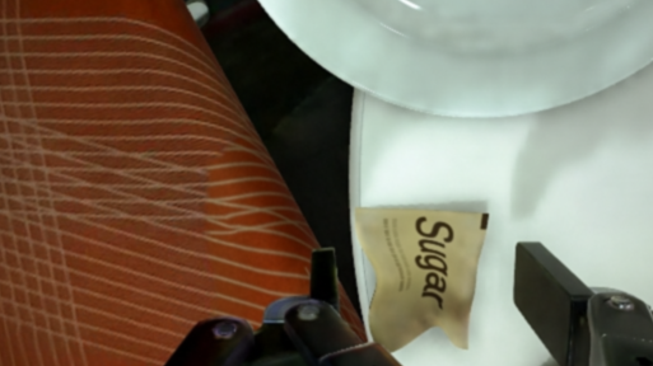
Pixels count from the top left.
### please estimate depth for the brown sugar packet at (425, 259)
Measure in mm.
187 millimetres

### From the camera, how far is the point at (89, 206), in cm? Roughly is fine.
46 centimetres

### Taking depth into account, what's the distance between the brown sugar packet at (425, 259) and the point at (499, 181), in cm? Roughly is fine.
4 centimetres

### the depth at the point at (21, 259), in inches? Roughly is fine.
19 inches

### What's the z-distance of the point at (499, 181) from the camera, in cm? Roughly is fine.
19 centimetres

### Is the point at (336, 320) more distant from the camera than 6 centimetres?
Yes

